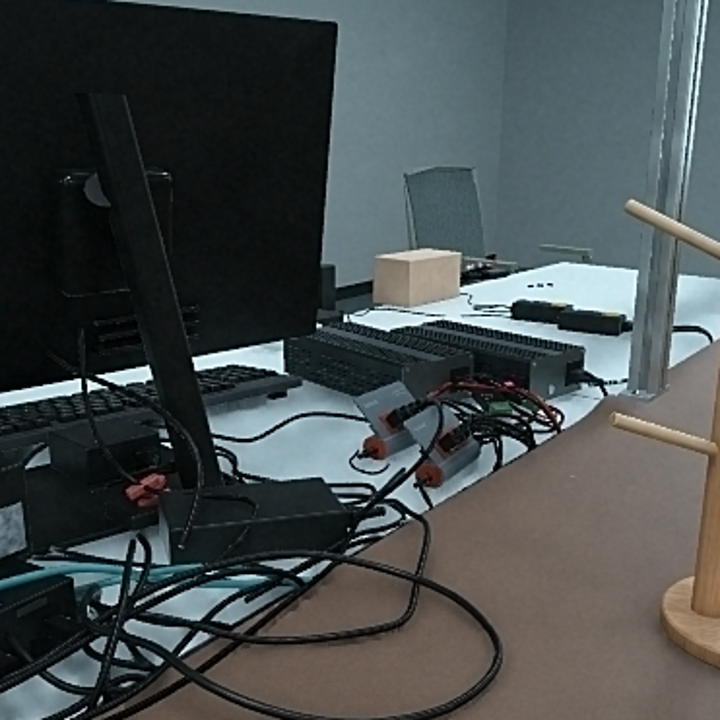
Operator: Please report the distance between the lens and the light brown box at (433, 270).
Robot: 189.5cm
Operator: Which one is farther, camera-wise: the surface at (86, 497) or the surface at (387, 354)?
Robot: the surface at (387, 354)
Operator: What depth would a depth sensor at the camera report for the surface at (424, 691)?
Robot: 56.6cm
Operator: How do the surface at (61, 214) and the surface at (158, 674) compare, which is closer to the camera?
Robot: the surface at (158, 674)
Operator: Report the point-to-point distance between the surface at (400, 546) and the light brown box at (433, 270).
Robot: 117.4cm
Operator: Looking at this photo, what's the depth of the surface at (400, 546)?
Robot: 77.1cm
